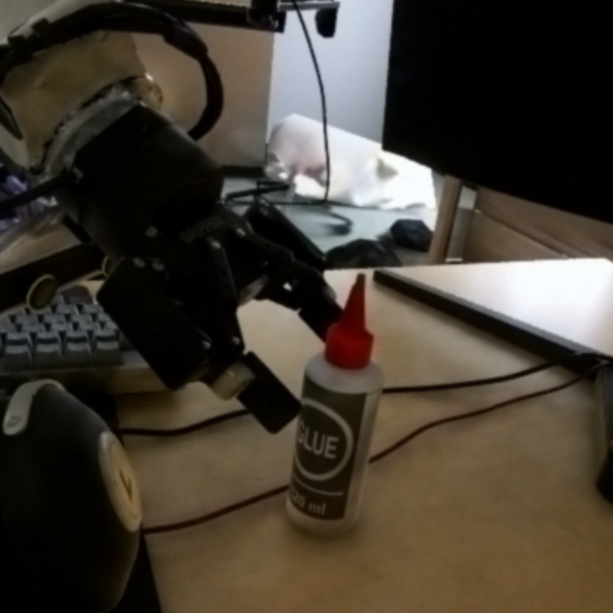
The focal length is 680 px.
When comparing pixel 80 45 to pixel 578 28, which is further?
pixel 578 28

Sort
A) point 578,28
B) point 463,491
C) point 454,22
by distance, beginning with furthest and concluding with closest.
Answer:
point 454,22
point 578,28
point 463,491

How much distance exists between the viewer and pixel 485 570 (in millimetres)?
365

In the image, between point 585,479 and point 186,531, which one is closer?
point 186,531

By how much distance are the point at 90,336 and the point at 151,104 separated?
19.4 cm

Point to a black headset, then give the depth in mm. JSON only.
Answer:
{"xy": [74, 502], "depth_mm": 264}

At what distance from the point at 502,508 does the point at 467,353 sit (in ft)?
0.71

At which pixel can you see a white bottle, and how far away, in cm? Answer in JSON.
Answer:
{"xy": [337, 401], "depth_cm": 33.9}

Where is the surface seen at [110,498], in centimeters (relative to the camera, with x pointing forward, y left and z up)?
(28.2, 8.2, -8.0)

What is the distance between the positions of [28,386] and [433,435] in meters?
0.29

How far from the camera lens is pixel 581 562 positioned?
1.248ft

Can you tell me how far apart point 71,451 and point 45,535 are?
36 mm

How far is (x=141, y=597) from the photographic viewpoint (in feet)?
1.05

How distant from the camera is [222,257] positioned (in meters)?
0.34

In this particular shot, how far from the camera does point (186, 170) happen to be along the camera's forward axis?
0.34 meters

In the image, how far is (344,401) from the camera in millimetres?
339

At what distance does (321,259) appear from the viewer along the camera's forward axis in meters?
0.41

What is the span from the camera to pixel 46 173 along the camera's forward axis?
13.65 inches

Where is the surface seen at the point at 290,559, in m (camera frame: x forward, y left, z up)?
(0.358, 0.009, -0.136)
